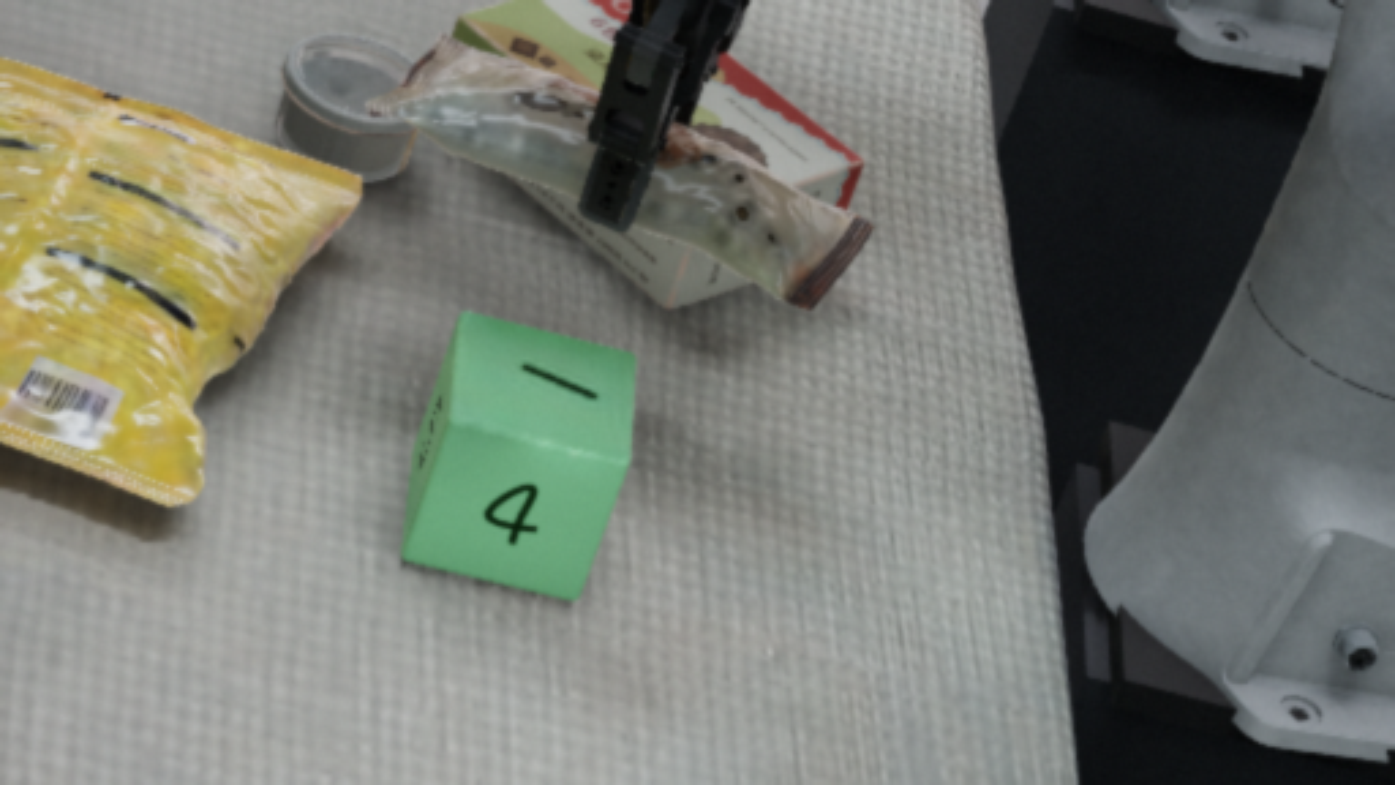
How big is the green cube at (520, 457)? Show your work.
Real size ≈ 9.6 cm
Opposite edges: (490, 580), (552, 332)
Apparent size = √((552 − 490)² + (580 − 332)²) = 256 px
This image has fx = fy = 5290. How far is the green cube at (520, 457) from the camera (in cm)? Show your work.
Depth = focal length × real size ÷ apparent size = 5290 × 9.6 ÷ 256 = 198.4 cm
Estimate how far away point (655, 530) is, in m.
2.016
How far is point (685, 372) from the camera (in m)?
2.107
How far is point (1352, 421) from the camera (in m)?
1.976
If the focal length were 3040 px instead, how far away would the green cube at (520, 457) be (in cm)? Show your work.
Depth = focal length × real size ÷ apparent size = 3040 × 9.6 ÷ 256 = 114.0 cm
